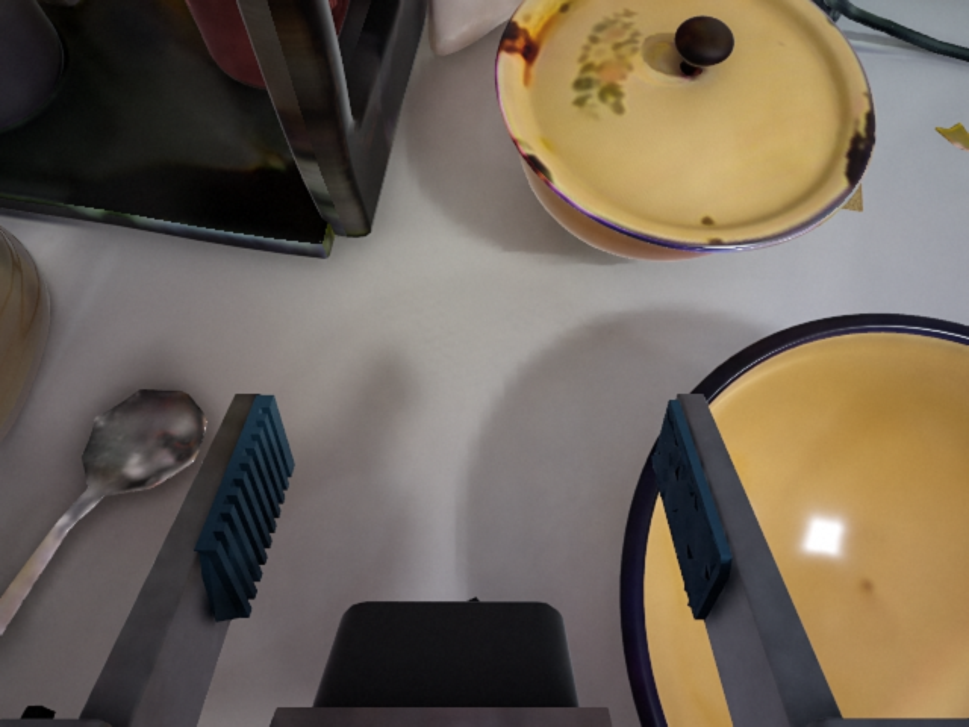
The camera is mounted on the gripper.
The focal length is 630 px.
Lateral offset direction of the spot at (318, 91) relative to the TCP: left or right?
I'm going with left.
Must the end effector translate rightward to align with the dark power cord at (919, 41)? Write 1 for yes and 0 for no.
1
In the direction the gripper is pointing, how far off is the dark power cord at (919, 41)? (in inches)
About 11.4 in along the axis.
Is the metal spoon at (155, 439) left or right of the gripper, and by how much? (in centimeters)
13.7 cm to the left.
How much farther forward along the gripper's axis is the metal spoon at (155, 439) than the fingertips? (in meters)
Estimated 0.080 m.
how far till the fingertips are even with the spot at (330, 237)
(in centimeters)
16.2 cm in the pointing direction.
